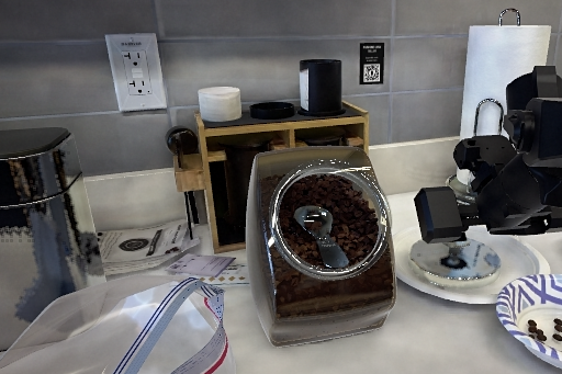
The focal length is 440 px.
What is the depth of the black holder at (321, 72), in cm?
69.6
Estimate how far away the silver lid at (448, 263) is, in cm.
59.6
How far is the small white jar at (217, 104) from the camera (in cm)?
64.9
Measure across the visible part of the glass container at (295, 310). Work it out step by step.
Physical size ~ 20.7 cm
Edges: (311, 145), (328, 338)
Apparent size = sqrt((328 - 311)**2 + (338 - 145)**2) = 194 px
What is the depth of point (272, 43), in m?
0.737
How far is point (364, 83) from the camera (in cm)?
82.0
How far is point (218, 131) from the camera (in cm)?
61.1
